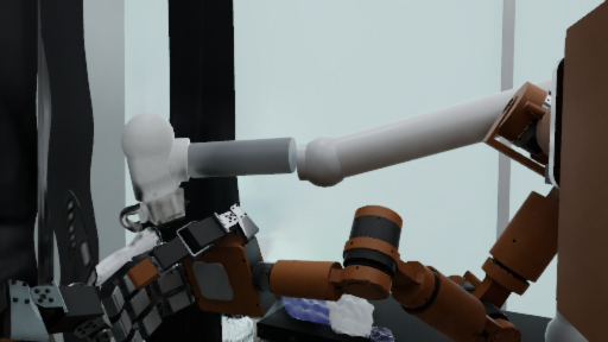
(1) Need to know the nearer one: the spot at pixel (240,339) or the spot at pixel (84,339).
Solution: The spot at pixel (84,339).
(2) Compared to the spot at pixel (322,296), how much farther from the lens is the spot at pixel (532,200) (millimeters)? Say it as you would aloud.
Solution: One hundred thirty-eight millimetres.
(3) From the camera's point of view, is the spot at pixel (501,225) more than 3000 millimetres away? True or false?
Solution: False.
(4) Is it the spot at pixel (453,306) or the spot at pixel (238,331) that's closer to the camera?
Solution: The spot at pixel (453,306).
